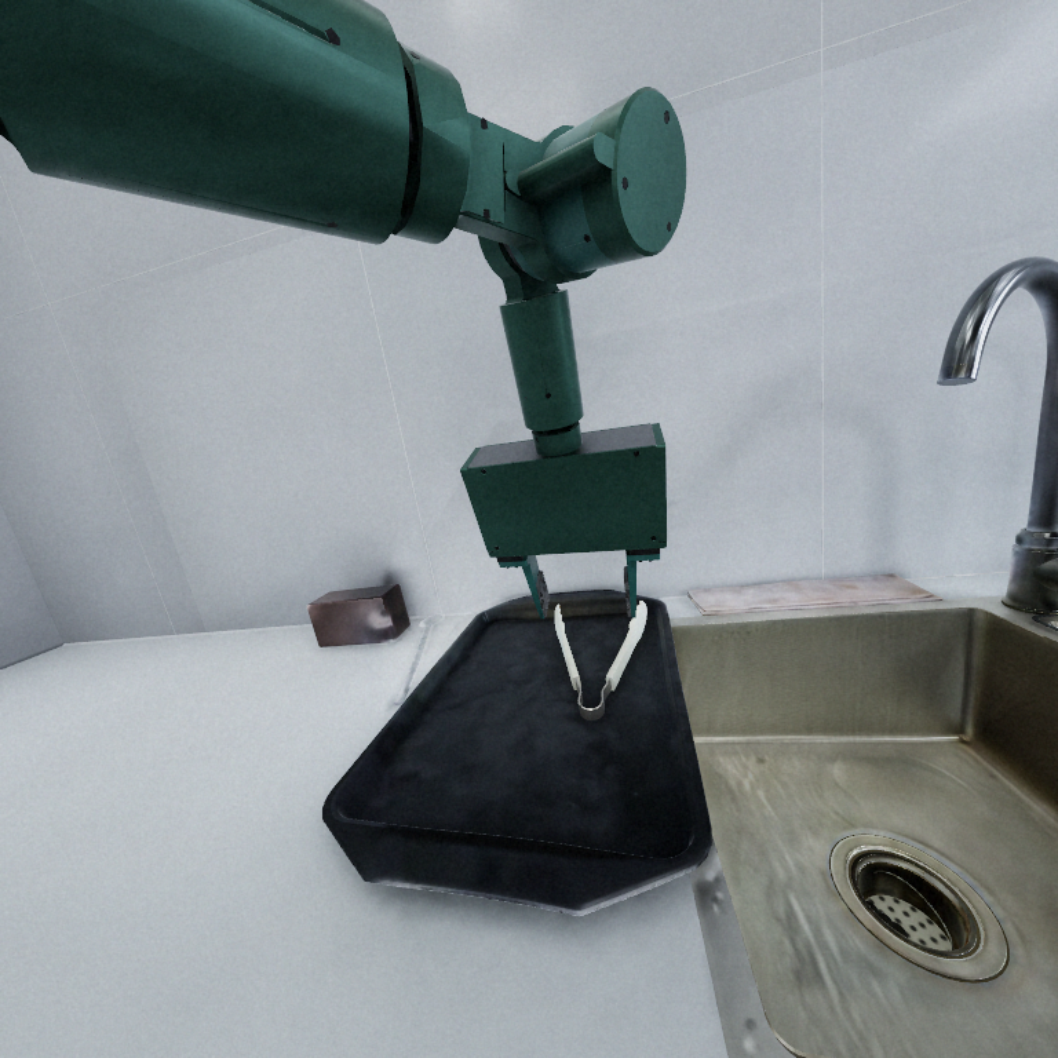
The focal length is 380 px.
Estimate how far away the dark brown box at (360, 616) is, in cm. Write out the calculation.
Actual span ≈ 14.9 cm
Opposite edges: (311, 622), (407, 611)
Apparent span = √((407 - 311)² + (622 - 611)²) = 97 px
Depth = focal length · actual span / apparent span = 380 · 14.9 / 97 = 58.4 cm
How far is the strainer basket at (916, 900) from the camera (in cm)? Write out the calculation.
Actual span ≈ 5.1 cm
Opposite edges: (898, 922), (933, 883)
Apparent span = √((933 - 898)² + (922 - 883)²) = 52 px
Depth = focal length · actual span / apparent span = 380 · 5.1 / 52 = 37.3 cm
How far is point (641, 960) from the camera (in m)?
0.195
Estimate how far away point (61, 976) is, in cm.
23.0
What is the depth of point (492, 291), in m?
0.540
